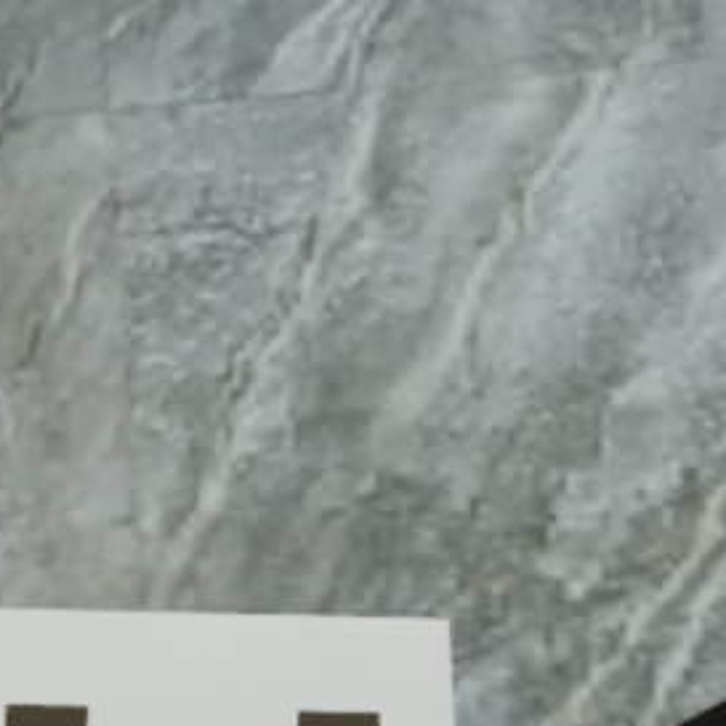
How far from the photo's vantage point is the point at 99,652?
0.11 metres

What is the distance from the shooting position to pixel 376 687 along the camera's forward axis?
111mm

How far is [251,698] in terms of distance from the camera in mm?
110

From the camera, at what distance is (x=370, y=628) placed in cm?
11.4

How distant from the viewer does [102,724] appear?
108 millimetres

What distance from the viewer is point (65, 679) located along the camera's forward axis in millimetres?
110

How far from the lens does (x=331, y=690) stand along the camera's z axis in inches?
4.36

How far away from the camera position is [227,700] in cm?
11.0

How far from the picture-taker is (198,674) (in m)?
0.11
